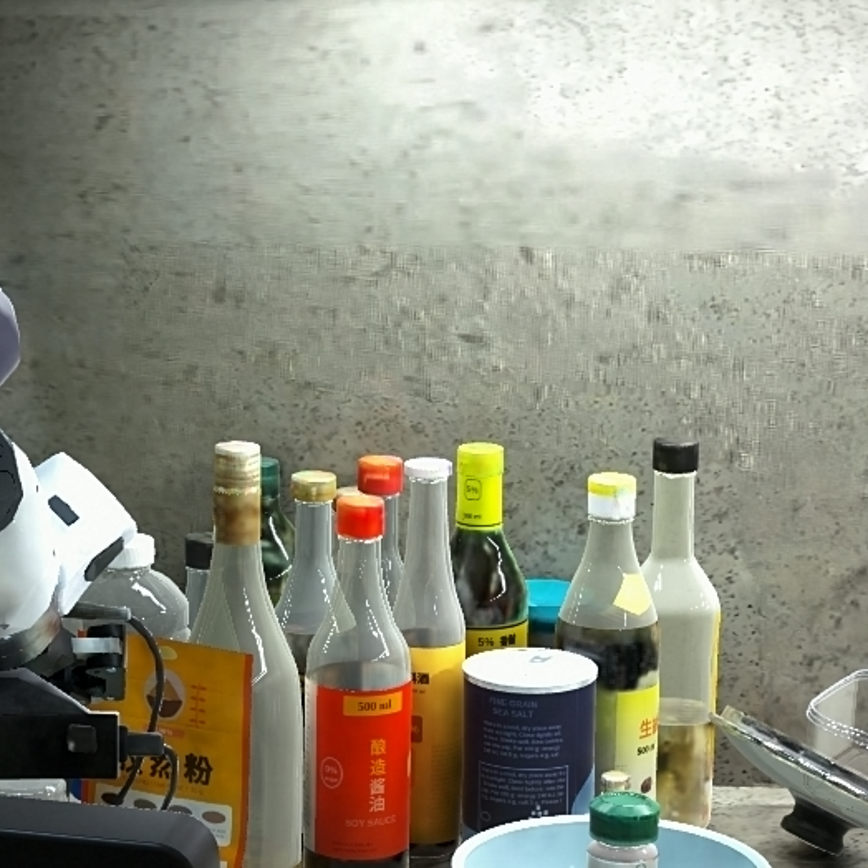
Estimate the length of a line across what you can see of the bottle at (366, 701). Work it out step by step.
True span ~ 6.7 cm
Edges: (305, 701), (410, 702)
Span in pixels = sqrt((410 - 305)**2 + (702 - 701)**2) = 105 px
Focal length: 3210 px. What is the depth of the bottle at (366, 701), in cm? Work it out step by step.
Distance = focal length * true span / span in pixels = 3210 * 6.7 / 105 = 204.8 cm
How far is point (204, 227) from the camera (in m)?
2.209
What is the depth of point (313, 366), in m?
2.222
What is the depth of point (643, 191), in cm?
218.6
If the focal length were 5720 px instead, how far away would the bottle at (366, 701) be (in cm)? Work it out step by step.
Distance = focal length * true span / span in pixels = 5720 * 6.7 / 105 = 365.0 cm
